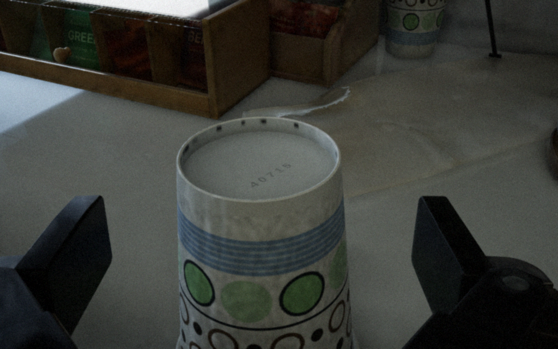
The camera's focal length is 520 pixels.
- pixel (535,320) distance from lens: 9 centimeters.
- which nearer pixel (274,125) or pixel (477,269): Pixel (477,269).
- nearer item, pixel (402,110) vs pixel (84,259): Pixel (84,259).
